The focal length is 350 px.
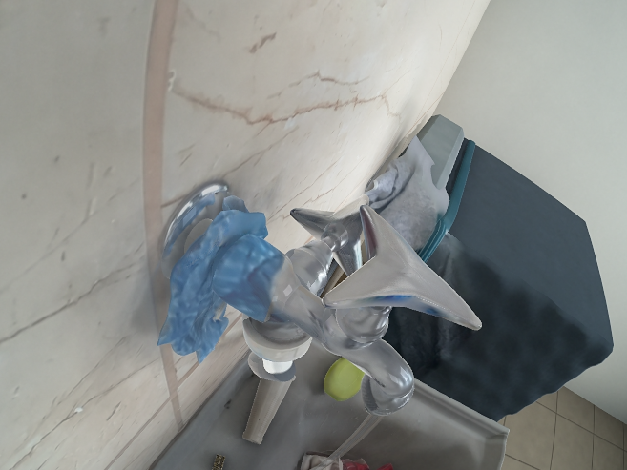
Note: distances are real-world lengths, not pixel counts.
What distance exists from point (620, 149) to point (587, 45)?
0.448 metres

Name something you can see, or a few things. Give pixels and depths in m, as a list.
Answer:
- off-white tapered tube [271,389]: 0.479 m
- blue cloth [216,271]: 0.153 m
- sink tap handle [391,271]: 0.113 m

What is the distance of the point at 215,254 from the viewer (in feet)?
0.506

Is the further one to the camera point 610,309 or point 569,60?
point 610,309

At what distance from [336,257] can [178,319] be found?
0.097 m

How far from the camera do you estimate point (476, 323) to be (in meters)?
0.115

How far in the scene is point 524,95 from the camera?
45.39 inches

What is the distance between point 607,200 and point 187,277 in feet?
5.525

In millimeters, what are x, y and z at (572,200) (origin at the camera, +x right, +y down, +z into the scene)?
(1137, -147, 1252)

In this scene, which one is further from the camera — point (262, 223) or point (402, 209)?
point (402, 209)

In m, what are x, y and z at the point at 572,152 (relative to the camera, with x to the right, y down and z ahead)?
(1.071, -0.341, 1.155)

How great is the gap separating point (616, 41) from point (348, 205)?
148.1cm

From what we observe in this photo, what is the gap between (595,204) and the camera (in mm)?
1197

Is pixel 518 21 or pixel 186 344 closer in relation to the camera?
pixel 186 344

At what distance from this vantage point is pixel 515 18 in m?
1.006

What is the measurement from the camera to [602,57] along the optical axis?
2.936 ft

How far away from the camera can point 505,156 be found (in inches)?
52.24

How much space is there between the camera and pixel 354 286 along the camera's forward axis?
0.347 ft
